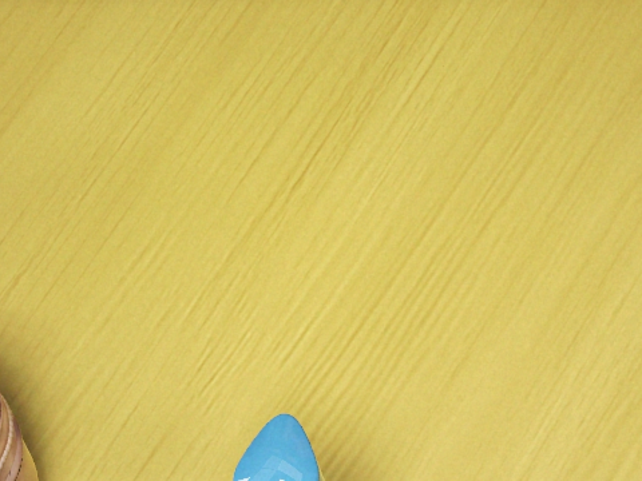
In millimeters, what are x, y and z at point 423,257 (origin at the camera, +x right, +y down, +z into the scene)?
(51, 8, 1420)

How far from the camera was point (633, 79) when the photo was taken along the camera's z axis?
1.455 metres

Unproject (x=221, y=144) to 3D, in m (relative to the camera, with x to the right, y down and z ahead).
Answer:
(-0.052, -0.050, 1.485)

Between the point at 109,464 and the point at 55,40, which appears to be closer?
the point at 109,464

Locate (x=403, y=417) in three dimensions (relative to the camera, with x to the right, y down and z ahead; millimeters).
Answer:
(40, 85, 1370)

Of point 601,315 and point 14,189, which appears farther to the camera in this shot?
point 14,189

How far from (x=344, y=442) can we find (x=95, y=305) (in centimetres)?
16.0

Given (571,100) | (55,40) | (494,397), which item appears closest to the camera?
(494,397)

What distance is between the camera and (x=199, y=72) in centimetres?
151.5

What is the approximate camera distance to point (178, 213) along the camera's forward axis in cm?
146.6

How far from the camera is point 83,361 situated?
1.426 metres

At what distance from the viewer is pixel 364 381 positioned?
4.546 feet

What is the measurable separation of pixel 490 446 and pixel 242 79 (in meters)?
0.270

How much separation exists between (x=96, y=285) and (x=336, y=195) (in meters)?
0.130

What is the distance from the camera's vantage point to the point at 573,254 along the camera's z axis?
140.3 centimetres

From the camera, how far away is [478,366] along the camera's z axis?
4.518ft

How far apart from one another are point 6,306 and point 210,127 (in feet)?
0.473

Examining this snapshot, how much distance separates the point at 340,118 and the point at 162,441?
0.205m

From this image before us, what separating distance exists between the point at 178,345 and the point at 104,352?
0.125 ft

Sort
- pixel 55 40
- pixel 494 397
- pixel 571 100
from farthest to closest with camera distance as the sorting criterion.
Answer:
1. pixel 55 40
2. pixel 571 100
3. pixel 494 397

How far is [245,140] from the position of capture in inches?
58.41

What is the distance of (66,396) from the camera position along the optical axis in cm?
141.6
